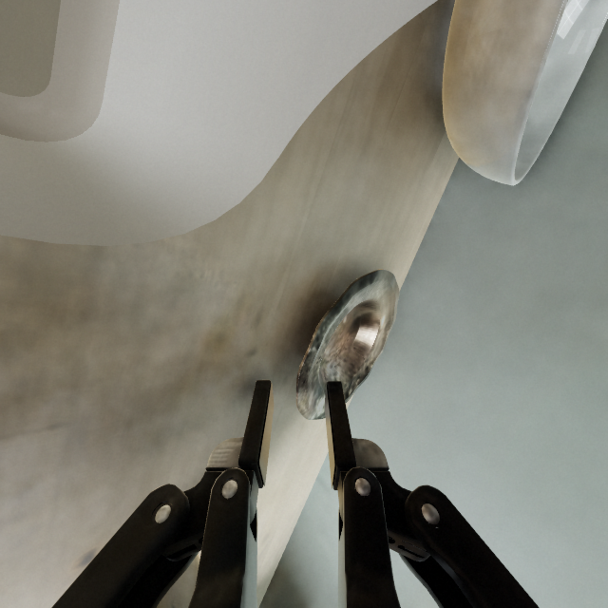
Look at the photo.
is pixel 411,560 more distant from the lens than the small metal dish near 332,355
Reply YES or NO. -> NO.
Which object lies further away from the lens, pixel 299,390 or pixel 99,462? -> pixel 299,390
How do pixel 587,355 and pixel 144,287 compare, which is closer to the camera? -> pixel 144,287
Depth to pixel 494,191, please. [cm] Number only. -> 17.6
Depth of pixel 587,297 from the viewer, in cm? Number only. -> 14.2
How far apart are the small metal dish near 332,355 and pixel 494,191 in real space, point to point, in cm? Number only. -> 18.4
